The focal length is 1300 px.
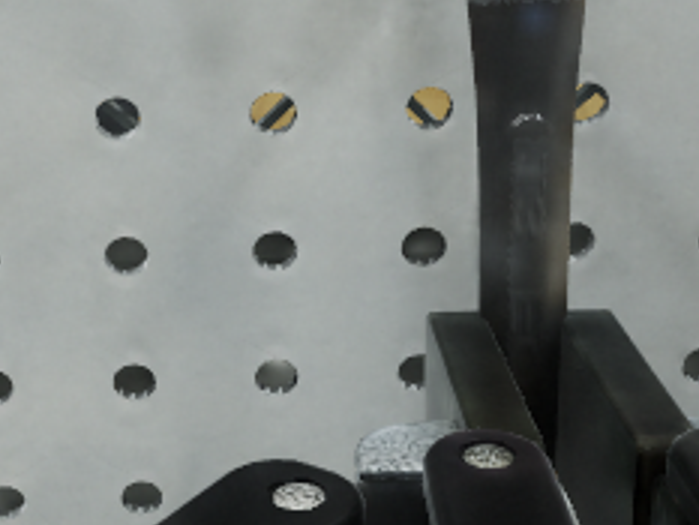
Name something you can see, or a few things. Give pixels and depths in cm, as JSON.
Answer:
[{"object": "silver wrench", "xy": [520, 232], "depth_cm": 16.1}]

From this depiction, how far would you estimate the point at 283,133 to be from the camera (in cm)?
21.1

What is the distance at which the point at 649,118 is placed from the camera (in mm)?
216

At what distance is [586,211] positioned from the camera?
223 millimetres

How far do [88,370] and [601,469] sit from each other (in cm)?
10.8

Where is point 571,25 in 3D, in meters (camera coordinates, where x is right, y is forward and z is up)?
(0.026, 0.153, 0.028)

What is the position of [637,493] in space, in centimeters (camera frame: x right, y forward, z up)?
(2.9, 13.8, -2.3)

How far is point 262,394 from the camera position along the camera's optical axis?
23.5 centimetres

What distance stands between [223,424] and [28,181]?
0.058 m

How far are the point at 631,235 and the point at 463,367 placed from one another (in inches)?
3.27

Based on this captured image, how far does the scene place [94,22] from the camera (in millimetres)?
199

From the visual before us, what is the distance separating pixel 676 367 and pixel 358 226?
6.4cm

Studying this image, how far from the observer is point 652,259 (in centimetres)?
22.9

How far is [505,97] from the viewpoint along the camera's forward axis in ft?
0.511

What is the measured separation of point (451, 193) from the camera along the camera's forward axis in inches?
8.63
